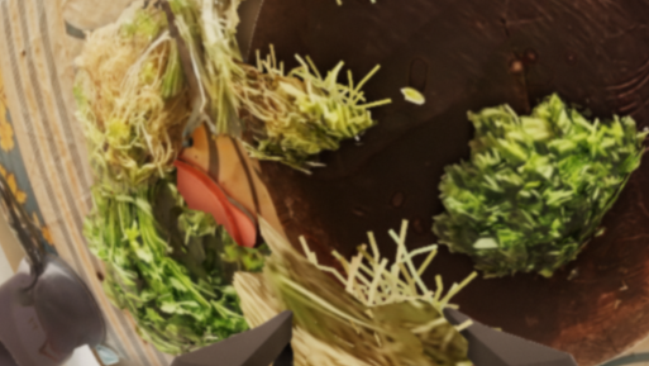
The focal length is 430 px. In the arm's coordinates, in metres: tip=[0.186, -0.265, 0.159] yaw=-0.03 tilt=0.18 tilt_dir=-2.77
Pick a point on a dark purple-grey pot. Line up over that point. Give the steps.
Dark purple-grey pot: pixel (30, 348)
Spot straight below the gripper: (395, 206)
Error right in the image: about -0.369 m
Error up in the image: about -0.180 m
Image right, in the arm's axes = (cos(yaw), sin(yaw)) = (cos(-0.03), sin(-0.03)) = (1.000, -0.030)
Image up, in the arm's axes = (-sin(yaw), cos(yaw)) = (0.030, 1.000)
Move = error right * image right + error up * image up = -0.369 * (1.000, -0.030) + (-0.180) * (0.030, 1.000) = (-0.374, -0.169) m
New position = tip + move = (0.186, -0.265) + (-0.374, -0.169) = (-0.188, -0.434) m
Distance to move = sqrt((-0.374)^2 + (-0.169)^2) = 0.410 m
Already lined up (within 0.02 m)? 0.410 >= 0.02, so no
